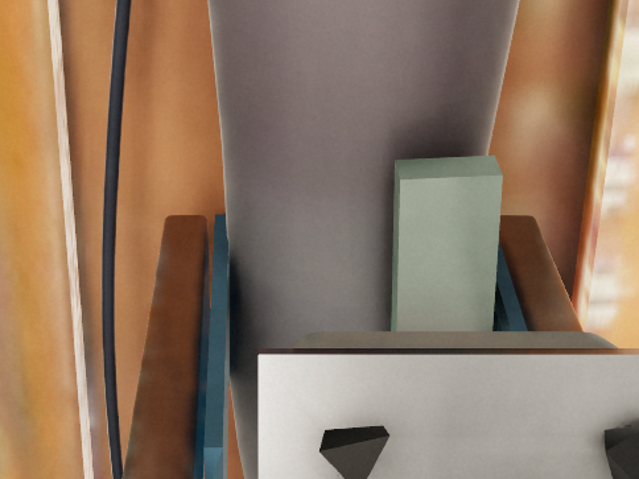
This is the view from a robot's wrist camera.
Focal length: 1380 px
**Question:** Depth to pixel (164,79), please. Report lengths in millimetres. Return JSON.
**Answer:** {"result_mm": 208}

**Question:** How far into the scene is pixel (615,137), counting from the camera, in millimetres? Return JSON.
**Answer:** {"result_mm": 205}

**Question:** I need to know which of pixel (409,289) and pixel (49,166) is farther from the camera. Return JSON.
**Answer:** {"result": "pixel (49,166)"}

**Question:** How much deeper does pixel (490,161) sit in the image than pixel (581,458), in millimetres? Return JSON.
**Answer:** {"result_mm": 85}

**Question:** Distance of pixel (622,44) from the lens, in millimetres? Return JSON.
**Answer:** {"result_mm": 198}

